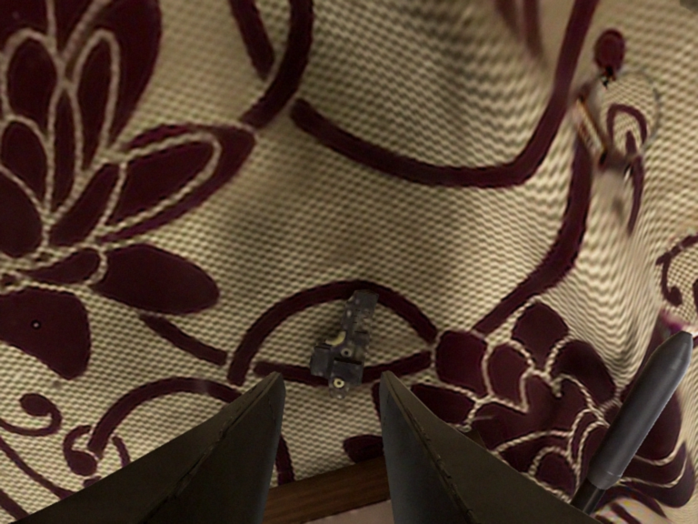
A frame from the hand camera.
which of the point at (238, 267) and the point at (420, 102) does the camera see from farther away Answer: point at (238, 267)
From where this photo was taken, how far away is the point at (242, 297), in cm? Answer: 12.0
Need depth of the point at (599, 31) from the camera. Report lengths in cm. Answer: 9.8
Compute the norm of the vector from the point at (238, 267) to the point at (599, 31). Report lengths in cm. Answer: 13.8
